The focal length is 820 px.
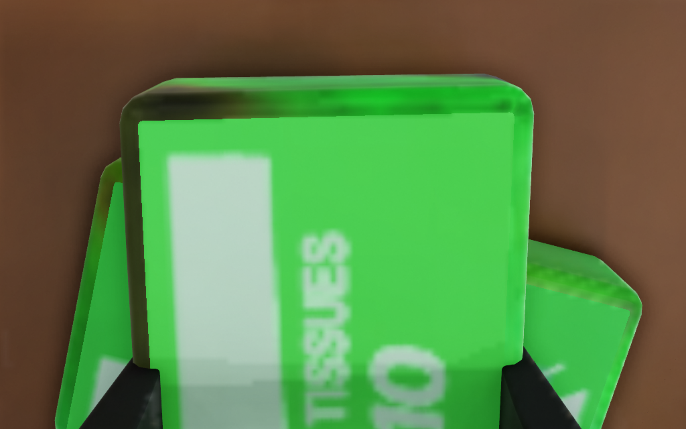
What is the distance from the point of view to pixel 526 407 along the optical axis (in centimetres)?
9.1

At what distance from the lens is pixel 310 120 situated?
9.2 cm

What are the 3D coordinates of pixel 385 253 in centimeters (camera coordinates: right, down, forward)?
(0.5, 0.5, 9.5)

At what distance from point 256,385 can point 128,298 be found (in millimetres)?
30

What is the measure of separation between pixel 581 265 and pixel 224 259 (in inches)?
2.38

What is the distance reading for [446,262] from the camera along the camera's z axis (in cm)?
9.6

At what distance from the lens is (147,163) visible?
9.3 centimetres

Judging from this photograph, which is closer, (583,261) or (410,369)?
(410,369)

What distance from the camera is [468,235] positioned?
95mm

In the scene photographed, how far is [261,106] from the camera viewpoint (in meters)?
0.092

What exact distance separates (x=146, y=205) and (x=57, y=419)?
4.9 centimetres

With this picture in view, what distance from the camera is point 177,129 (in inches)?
3.61

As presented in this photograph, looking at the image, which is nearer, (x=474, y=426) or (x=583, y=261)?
(x=474, y=426)

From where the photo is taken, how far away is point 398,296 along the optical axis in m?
0.097

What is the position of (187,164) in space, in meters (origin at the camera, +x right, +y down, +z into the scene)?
(-0.018, -0.006, 0.093)

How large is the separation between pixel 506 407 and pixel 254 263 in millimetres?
34
